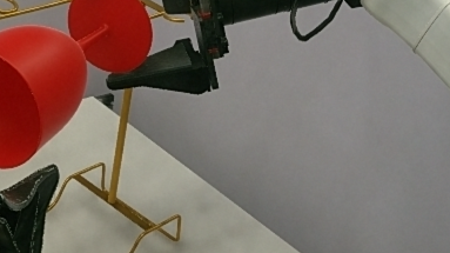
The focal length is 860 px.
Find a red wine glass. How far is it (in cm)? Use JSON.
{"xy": [26, 91], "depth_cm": 62.0}
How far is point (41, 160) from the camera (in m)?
1.266
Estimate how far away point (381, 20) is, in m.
0.622
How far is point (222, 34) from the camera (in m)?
0.688
